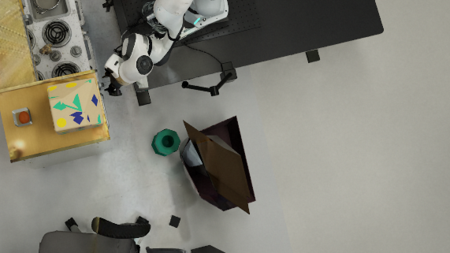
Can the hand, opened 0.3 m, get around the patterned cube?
Yes.

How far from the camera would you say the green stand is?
3.42 m.

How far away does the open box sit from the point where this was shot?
3.05 m.

